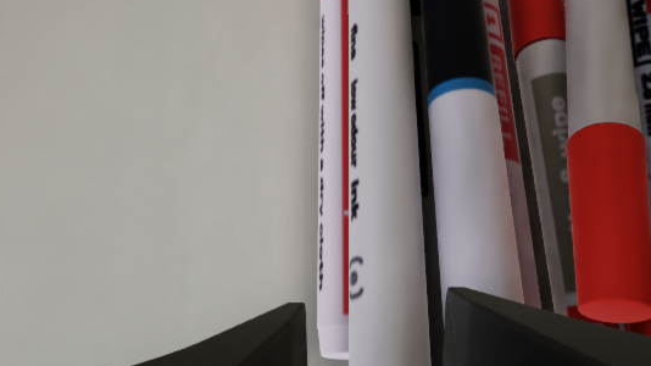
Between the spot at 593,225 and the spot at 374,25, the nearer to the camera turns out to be the spot at 593,225.
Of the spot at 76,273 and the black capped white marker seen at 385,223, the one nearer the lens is the black capped white marker seen at 385,223.
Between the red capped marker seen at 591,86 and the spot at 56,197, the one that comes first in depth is the red capped marker seen at 591,86.
